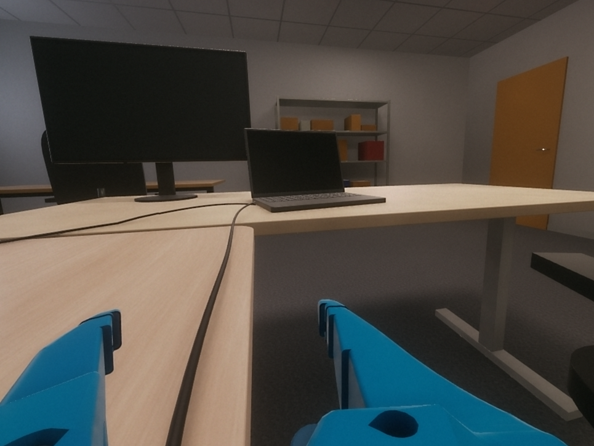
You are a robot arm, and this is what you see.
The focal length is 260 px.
**Side of pixel (233, 247) with respect to the end effector: left or right?**
left

**To point directly at pixel (134, 386), which way does the arm need to shift in the wrist camera view, upward or downward?**
down

**Looking at this frame, should the TCP go left to align with pixel (134, 386)? Reply YES or NO.**
YES

**Which way is pixel (56, 303), left or right of the gripper jaws?**
left

**Along the line the hand is pointing, how far ahead of the fingertips does pixel (233, 247) lie, in cm? A rough figure will do.**
22 cm

